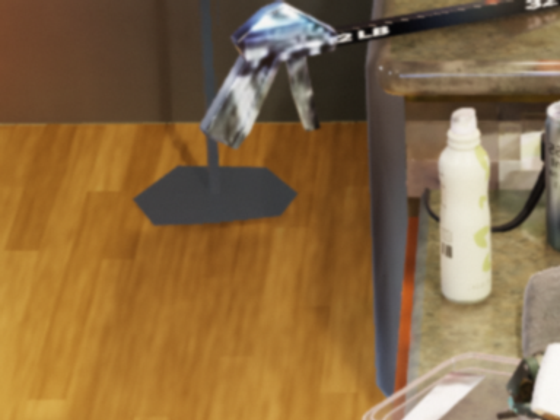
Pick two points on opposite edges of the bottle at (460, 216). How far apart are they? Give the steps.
Real size ~ 5.0 cm
Opposite edges: (440, 217), (489, 216)
Size in pixels = sqrt((489 - 440)**2 + (217 - 216)**2) = 49 px
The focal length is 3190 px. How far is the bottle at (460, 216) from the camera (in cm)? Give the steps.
Distance = focal length * real size / size in pixels = 3190 * 5.0 / 49 = 325.5 cm
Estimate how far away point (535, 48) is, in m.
3.40
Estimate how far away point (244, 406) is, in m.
4.94
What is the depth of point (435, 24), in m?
3.45
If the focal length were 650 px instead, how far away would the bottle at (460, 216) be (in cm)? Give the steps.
Distance = focal length * real size / size in pixels = 650 * 5.0 / 49 = 66.3 cm
